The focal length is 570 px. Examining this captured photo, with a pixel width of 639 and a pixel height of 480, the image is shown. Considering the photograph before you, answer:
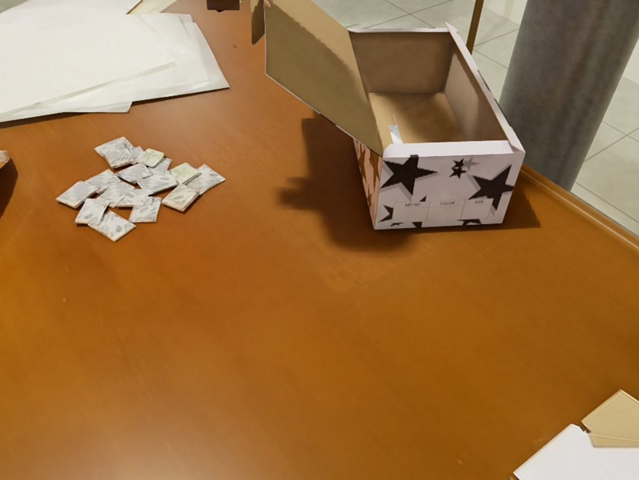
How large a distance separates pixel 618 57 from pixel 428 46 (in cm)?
24.7

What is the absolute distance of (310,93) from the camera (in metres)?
0.520

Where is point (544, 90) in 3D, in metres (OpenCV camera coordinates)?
(0.312, -0.208, 0.772)

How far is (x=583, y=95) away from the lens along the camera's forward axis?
0.759 meters

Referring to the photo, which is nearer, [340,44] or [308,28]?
[308,28]

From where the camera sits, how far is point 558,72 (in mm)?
746

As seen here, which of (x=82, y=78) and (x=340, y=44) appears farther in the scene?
(x=82, y=78)

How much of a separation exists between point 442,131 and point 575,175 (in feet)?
0.926

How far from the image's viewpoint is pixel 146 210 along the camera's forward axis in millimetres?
636

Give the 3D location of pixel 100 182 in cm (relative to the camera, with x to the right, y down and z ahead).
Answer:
(-25.2, -6.6, 66.7)

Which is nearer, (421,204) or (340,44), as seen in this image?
(421,204)

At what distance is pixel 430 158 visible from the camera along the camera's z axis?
0.556 m

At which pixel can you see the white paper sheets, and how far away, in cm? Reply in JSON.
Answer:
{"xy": [72, 53], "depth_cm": 83.7}

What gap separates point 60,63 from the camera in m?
0.818

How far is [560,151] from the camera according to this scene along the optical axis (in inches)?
32.59

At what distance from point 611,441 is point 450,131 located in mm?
435

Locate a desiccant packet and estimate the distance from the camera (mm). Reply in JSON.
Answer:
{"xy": [106, 224], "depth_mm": 621}

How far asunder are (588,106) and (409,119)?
0.253 m

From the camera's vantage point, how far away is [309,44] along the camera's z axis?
1.951 ft

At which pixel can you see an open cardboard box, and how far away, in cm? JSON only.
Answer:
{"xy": [401, 183], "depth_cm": 57.6}
